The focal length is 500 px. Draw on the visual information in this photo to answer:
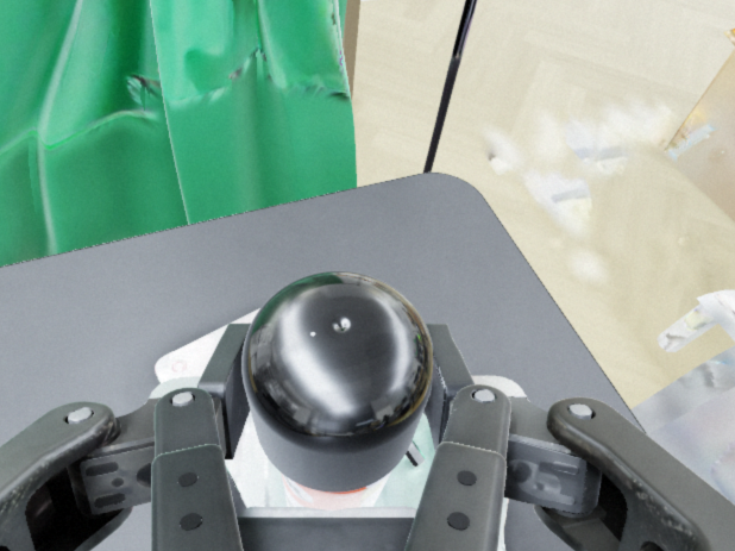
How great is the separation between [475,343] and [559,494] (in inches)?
12.23

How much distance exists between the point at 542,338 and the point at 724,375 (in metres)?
0.28

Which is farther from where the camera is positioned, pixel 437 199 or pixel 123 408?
pixel 437 199

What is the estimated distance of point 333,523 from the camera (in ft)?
0.26

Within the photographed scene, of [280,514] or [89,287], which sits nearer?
[280,514]

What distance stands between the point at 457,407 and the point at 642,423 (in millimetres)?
668

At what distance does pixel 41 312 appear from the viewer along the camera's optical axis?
0.39 m

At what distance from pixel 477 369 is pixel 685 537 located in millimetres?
326

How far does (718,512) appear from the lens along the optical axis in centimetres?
7.7

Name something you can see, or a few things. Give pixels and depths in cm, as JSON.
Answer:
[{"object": "black lid", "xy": [324, 348], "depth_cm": 11.7}]

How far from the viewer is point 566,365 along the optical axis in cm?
40.5

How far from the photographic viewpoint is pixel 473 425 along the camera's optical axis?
0.319ft

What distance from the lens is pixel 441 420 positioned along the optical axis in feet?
0.38

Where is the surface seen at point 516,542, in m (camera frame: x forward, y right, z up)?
(0.324, 0.098, -0.175)

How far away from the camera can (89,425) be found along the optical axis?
95mm

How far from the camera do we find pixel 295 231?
460mm

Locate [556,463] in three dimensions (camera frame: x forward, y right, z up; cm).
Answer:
(10.1, 3.8, -3.8)
